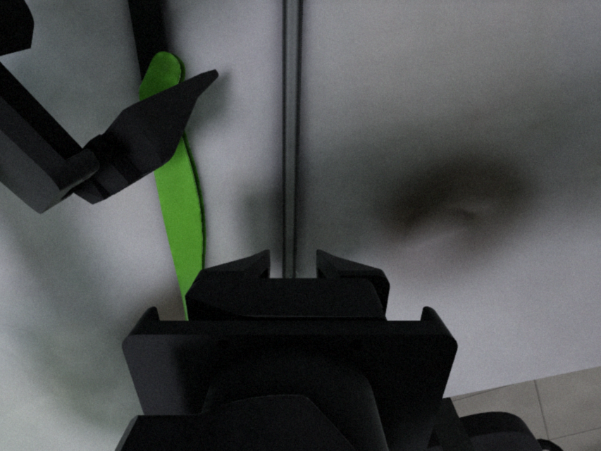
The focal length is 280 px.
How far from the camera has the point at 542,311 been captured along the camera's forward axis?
0.257 meters

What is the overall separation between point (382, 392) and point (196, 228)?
166 mm

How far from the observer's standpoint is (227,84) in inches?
6.95

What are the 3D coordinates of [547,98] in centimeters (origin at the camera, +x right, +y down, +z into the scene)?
(16.0, -8.3, 18.1)

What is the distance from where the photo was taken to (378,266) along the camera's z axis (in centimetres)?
23.6

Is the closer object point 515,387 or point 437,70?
point 437,70

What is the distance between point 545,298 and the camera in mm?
251

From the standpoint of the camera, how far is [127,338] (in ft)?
0.267

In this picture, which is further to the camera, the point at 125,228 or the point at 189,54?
the point at 125,228

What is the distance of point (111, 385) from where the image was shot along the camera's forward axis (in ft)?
0.987

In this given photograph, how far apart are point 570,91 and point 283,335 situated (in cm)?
23.5

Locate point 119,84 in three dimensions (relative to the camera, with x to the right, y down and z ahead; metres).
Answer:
(-0.117, -0.091, 0.176)

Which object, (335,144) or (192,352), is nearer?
(192,352)

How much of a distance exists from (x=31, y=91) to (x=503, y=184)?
0.332 m

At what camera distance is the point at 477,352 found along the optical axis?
28.0 centimetres

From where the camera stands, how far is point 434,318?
8.9 cm

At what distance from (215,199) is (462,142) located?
182mm
